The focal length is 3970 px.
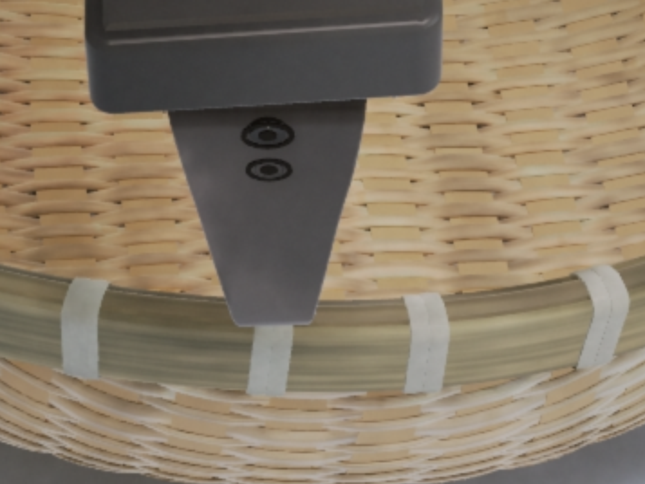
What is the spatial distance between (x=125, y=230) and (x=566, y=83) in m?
0.105

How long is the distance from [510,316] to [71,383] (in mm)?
79

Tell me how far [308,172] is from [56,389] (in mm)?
134

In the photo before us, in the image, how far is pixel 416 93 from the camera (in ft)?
1.805

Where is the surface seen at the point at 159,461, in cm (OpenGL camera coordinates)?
(-2.9, -3.9, -70.7)

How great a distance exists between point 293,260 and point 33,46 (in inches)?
10.39

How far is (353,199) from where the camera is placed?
2.674 feet

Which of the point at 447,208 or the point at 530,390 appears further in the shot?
the point at 447,208

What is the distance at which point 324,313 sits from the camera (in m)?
0.668

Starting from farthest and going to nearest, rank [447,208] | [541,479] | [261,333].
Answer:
[447,208] → [541,479] → [261,333]

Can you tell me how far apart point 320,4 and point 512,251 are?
0.271 meters

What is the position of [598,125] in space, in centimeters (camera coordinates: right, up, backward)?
(5.8, 2.4, -83.4)

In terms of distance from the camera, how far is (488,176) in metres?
0.825

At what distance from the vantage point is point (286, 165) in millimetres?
568

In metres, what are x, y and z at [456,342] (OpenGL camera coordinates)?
(0.023, -0.017, -0.670)

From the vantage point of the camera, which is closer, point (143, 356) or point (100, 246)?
point (143, 356)

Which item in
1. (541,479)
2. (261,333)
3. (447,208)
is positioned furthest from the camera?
(447,208)

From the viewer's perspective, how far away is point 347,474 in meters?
0.709

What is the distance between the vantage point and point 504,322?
0.670m

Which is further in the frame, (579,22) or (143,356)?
(579,22)

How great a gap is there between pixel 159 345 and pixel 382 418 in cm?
4.4

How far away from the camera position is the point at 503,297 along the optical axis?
0.672 metres

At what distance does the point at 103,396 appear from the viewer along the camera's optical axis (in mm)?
689
